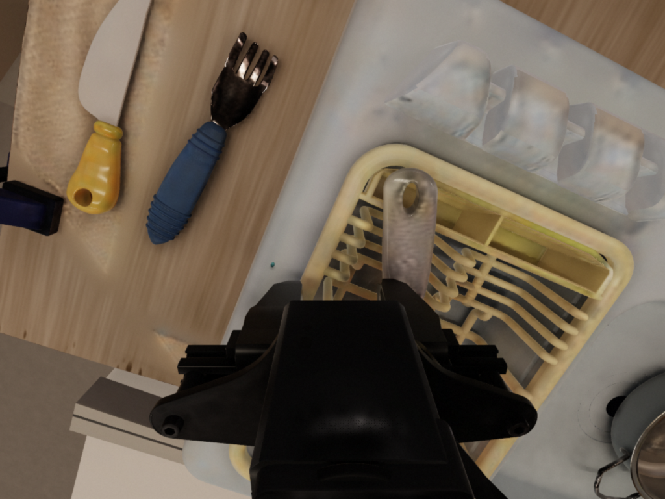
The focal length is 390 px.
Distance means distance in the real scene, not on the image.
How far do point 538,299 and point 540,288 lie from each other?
0.035 feet

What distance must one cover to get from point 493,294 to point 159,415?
0.175 m

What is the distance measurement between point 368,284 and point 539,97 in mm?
135

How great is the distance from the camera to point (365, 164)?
0.498ft

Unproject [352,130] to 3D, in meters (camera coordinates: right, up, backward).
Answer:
(0.008, 0.048, -0.156)

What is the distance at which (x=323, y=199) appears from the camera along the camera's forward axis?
0.164 m

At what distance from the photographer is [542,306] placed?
193 millimetres

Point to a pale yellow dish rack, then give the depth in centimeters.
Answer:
(490, 232), 16.3 centimeters

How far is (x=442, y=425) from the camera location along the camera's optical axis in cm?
5.9

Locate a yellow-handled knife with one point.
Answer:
[110,44]

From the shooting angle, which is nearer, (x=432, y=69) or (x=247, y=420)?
(x=247, y=420)

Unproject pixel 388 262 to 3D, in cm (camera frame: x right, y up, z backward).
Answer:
(2.3, -0.6, -16.1)

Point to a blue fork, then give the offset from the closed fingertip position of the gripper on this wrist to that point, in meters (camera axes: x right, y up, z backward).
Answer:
(241, 102), offset (-0.057, 0.107, -0.065)

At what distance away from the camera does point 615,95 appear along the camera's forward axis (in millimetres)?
151

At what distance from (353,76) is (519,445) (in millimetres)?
277

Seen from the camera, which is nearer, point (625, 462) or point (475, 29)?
point (475, 29)

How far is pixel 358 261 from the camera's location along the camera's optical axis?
0.207m

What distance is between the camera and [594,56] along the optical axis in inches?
5.80

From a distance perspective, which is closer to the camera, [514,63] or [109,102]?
[514,63]

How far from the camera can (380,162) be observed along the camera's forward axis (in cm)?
15.2
